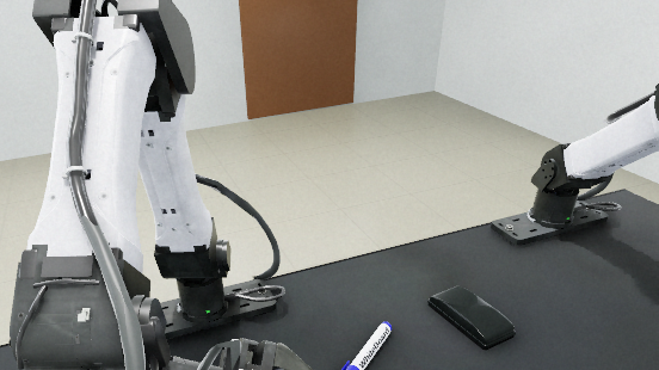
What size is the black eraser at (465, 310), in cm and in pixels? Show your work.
Physical size ≈ 10.7 cm
Opposite edges: (441, 291), (504, 341)
Size in the image = √((504 − 441)² + (341 − 291)²) = 80 px
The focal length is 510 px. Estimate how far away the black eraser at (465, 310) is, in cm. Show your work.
Distance = focal length × physical size ÷ size in the image = 510 × 10.7 ÷ 80 = 68.2 cm
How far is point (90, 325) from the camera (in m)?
0.299
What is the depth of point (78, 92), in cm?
33.3
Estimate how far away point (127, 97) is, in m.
0.354
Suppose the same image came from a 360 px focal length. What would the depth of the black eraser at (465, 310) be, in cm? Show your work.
Distance = focal length × physical size ÷ size in the image = 360 × 10.7 ÷ 80 = 48.1 cm
